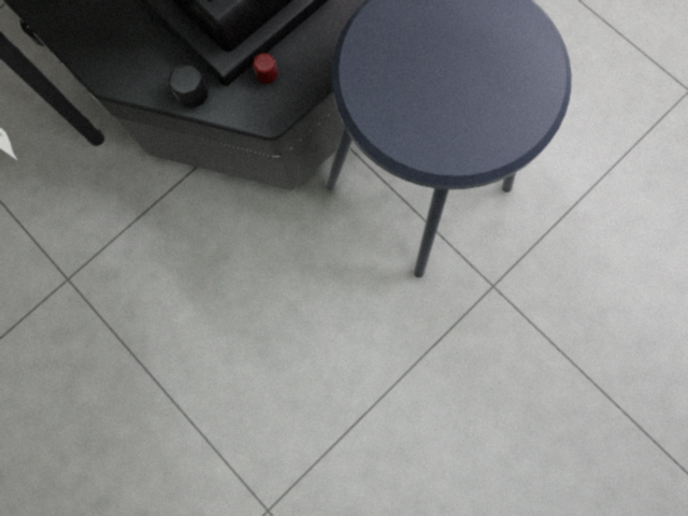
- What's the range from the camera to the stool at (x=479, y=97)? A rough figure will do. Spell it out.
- Seventy-seven centimetres.
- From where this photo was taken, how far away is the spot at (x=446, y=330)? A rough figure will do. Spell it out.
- One hundred sixteen centimetres.
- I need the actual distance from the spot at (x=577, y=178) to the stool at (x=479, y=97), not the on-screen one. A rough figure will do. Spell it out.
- Fifty-five centimetres.
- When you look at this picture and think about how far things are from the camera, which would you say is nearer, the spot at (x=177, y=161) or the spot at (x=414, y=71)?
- The spot at (x=414, y=71).
